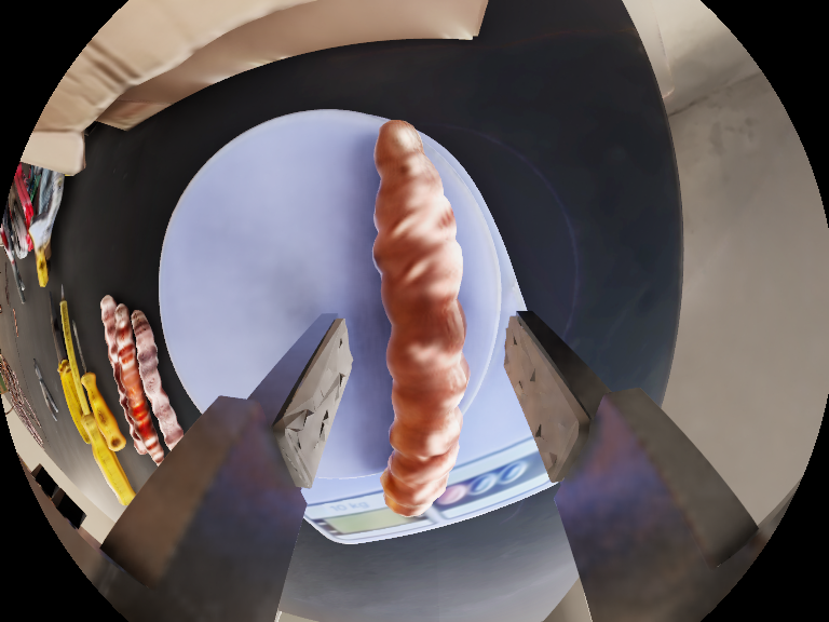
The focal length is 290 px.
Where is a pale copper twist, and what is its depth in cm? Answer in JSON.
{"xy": [150, 355], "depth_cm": 12.9}
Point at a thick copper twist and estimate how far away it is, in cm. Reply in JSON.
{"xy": [406, 215], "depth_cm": 6.4}
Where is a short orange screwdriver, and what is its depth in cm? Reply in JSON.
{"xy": [113, 442], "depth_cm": 13.8}
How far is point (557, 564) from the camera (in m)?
0.164
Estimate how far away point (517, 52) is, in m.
0.102
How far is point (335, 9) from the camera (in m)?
0.073
